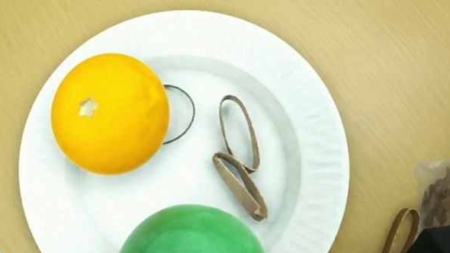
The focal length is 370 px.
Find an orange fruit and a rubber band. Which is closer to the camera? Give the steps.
Orange fruit: at (104, 110), depth ≈ 19.4 cm
Rubber band: at (254, 205), depth ≈ 23.3 cm
Depths: 19.4 < 23.3
Closer: orange fruit
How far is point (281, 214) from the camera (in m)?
0.241
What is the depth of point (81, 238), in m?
0.231
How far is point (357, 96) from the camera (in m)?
0.265
